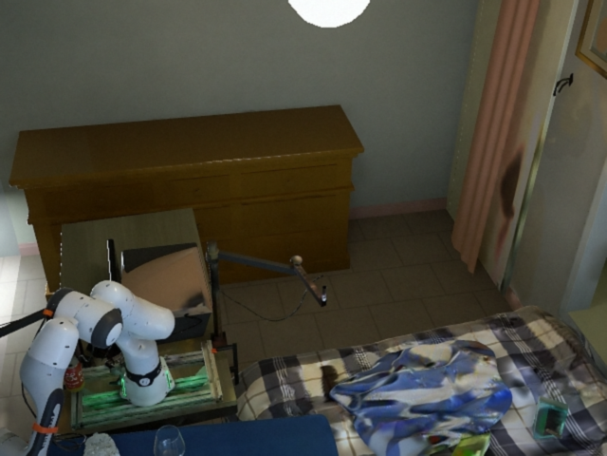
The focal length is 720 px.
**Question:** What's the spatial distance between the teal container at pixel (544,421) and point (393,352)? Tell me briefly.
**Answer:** Roughly 0.61 m in a straight line.

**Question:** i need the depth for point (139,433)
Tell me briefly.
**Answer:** Roughly 2.28 m from the viewpoint.

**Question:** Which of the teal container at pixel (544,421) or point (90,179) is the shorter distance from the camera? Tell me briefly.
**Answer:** The teal container at pixel (544,421) is closest.

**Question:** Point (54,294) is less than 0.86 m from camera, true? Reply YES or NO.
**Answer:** NO.

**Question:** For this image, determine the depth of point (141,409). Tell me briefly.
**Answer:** I'd estimate 2.42 m.

